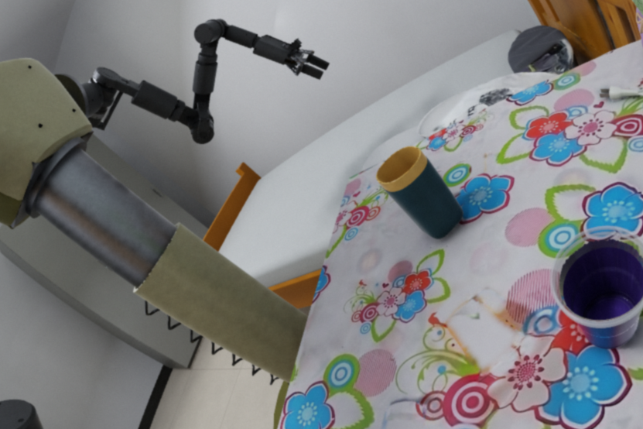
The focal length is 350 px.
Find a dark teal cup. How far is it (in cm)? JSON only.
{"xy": [430, 193], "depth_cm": 38.7}
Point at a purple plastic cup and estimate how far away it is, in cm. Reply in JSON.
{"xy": [593, 264], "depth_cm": 22.8}
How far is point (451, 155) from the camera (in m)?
0.529
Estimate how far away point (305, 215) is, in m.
1.307
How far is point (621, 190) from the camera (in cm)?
28.1
